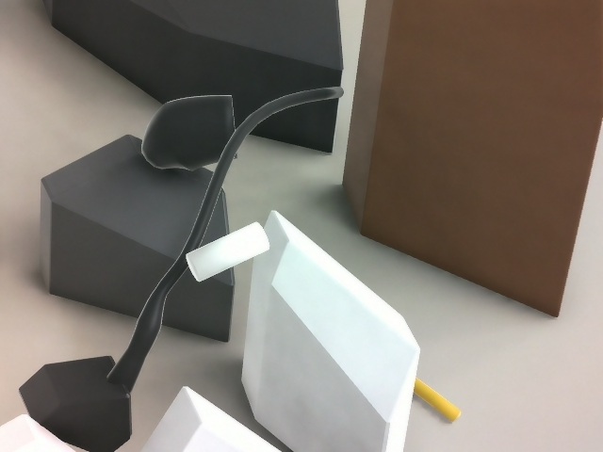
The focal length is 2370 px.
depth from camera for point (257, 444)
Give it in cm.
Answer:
~75.5 cm
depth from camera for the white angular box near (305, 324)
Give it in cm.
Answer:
~80.5 cm
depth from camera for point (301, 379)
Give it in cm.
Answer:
~82.1 cm
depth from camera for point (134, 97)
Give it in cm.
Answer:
~98.7 cm
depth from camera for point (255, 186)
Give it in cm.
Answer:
~95.1 cm
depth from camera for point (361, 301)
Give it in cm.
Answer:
~80.1 cm
